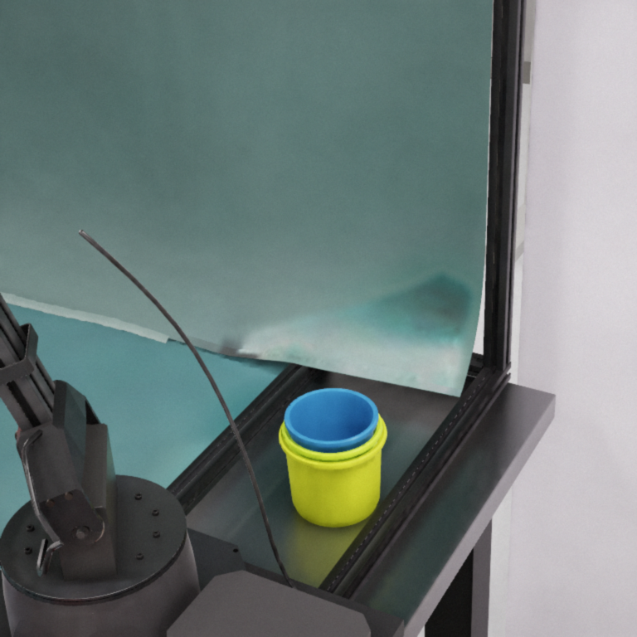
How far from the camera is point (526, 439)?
1.021 meters

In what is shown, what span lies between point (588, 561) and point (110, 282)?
1.858 feet

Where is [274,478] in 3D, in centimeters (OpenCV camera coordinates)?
(-3.6, 13.3, 99.2)

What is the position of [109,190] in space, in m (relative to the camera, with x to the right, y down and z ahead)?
(-0.210, -0.129, 1.192)

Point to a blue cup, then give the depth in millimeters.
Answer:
(326,433), 966 millimeters

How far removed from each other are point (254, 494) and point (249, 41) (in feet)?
1.271

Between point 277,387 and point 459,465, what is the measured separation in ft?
0.612

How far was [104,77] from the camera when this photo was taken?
3.701 ft

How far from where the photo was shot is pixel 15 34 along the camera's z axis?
1.159 meters

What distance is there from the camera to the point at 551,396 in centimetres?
107.2

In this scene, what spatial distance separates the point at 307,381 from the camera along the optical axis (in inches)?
43.22

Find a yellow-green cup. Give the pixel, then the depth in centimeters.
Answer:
(351,479), 90.9 centimeters

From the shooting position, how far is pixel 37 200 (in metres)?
1.248

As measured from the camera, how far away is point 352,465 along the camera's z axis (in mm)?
895

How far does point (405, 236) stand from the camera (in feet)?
3.416

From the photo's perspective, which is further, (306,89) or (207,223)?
(207,223)

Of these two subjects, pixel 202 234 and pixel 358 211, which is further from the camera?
pixel 202 234

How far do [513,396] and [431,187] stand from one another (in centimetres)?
21.1

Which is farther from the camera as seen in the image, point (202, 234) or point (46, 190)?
point (46, 190)
